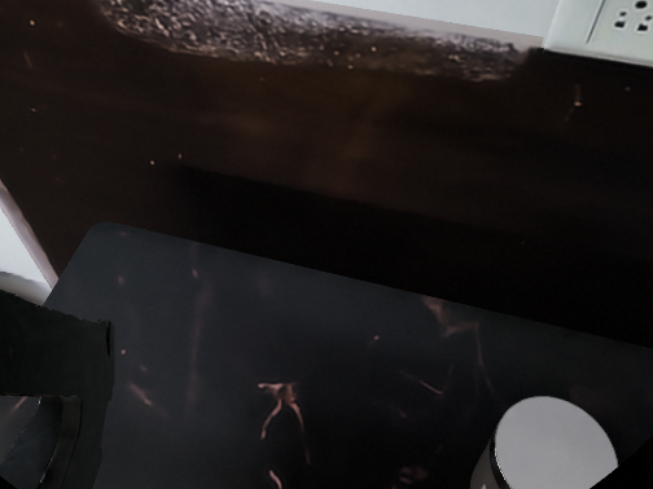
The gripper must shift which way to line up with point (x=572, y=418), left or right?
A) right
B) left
A)
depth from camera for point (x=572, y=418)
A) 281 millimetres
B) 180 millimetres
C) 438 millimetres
C)
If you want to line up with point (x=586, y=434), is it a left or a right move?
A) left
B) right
B)
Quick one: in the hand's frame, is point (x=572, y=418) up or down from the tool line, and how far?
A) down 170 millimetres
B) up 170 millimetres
A)
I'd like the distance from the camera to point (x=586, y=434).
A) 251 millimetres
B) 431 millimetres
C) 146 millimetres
B)
